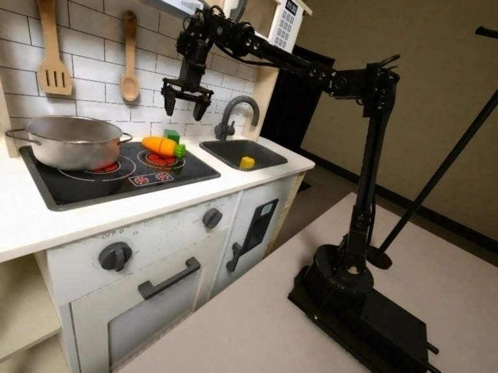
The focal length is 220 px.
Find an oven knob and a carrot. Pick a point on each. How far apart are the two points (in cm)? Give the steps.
Oven knob: pixel (213, 220), depth: about 42.5 cm
Carrot: pixel (175, 149), depth: about 44.1 cm
Difference across the image: about 16.3 cm
Depth difference = 44.1 - 42.5 = 1.6 cm
Distance = sqrt(difference across the image^2 + depth difference^2) = sqrt(16.3^2 + 1.6^2) = 16.4 cm
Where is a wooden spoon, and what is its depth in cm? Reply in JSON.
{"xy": [128, 90], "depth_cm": 43.9}
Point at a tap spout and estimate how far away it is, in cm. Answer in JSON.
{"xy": [247, 100], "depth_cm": 65.2}
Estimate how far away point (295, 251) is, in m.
0.494
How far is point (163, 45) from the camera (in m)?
0.462
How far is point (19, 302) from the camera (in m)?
0.327
